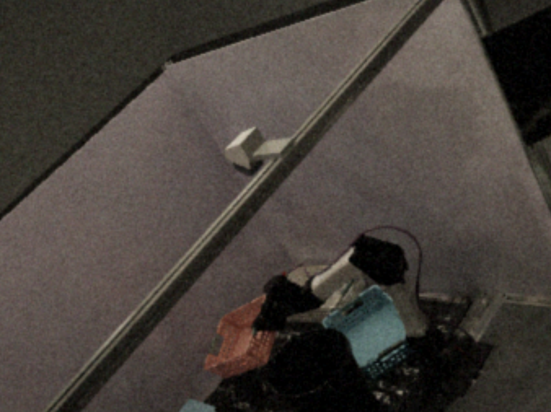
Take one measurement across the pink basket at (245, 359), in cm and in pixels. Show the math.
Real span ≈ 27.8 cm
Edge pixels: (230, 376), (259, 296)
Span in pixels = √((259 − 230)² + (376 − 296)²) = 85 px
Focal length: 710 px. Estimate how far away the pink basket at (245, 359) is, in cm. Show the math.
Distance from the camera = focal length × real span ÷ span in pixels = 710 × 27.8 ÷ 85 = 232.2 cm
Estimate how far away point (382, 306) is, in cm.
225.1
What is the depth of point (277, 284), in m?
1.935
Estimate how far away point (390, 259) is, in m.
1.731
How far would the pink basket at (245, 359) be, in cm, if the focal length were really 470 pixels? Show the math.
Distance from the camera = focal length × real span ÷ span in pixels = 470 × 27.8 ÷ 85 = 153.7 cm
